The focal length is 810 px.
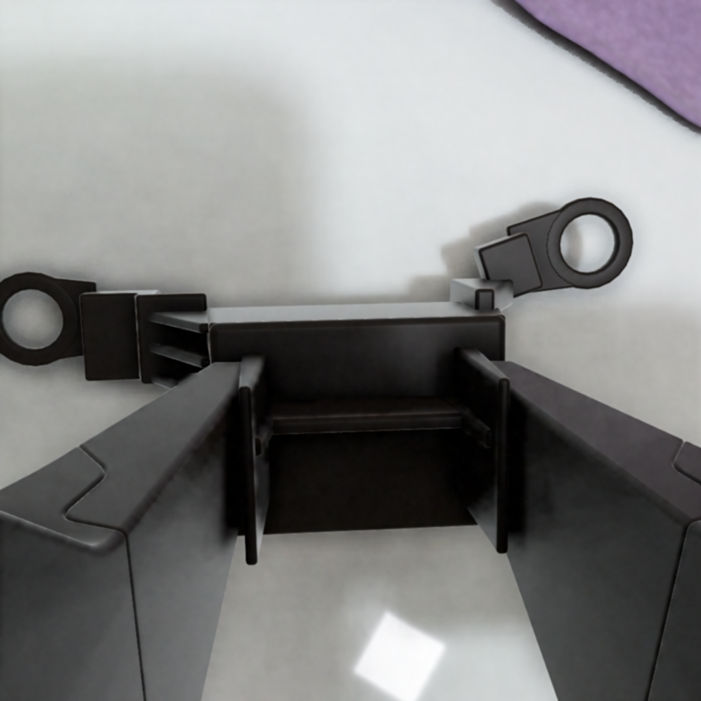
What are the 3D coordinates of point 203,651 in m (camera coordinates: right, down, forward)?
(-0.015, 0.031, 0.084)

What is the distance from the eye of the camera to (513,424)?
0.094 metres

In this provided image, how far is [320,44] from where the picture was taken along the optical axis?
0.523 ft

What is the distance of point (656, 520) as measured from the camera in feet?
0.212

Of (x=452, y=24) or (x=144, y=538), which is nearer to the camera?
(x=144, y=538)

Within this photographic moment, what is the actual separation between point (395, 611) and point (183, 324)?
0.067m

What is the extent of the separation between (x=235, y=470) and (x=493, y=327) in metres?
0.041

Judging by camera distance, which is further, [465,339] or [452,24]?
[452,24]

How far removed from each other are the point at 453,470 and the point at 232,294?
0.192 ft

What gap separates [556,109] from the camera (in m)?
0.162

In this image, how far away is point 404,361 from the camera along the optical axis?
11.3 cm

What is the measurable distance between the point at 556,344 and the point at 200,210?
0.240 feet

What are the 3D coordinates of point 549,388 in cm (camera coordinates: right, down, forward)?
(2.3, 0.4, 9.5)

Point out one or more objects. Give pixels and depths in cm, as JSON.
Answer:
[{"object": "small black bracket", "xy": [328, 372], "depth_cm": 11.2}]

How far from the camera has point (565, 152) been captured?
0.529 feet

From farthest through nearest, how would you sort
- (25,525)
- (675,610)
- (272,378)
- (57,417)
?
(57,417) → (272,378) → (675,610) → (25,525)

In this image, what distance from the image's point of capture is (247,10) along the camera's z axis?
0.522ft

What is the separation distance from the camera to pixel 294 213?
155mm
